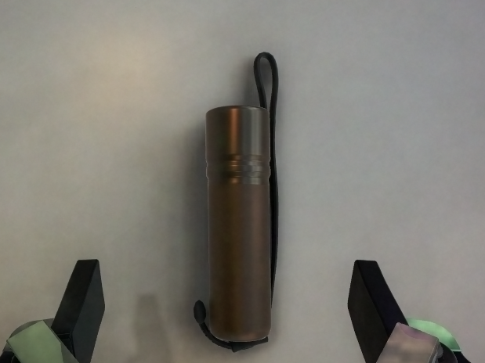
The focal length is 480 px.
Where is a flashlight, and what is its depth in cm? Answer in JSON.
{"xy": [235, 238], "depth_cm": 18.4}
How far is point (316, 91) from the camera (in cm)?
21.4
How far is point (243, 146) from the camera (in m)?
0.186
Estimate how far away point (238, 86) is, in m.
0.216
